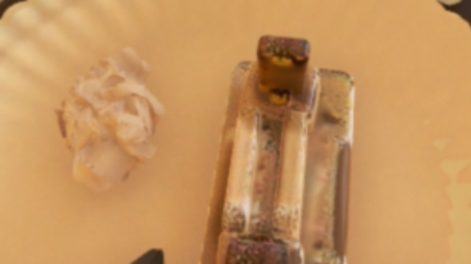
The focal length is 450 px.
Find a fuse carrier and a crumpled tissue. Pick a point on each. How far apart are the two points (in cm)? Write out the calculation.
Fuse carrier: at (271, 121), depth ≈ 11.6 cm
Crumpled tissue: at (100, 142), depth ≈ 11.8 cm
Gap in the image plane ≈ 4.6 cm
Depth gap = 11.8 − 11.6 = 0.2 cm
Straight-line distance = √(gap in the image plane² + depth gap²) = √(4.6² + 0.2²) = 4.6 cm
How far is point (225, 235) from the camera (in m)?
0.100
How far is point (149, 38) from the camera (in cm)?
16.2
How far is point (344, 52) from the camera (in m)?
0.155
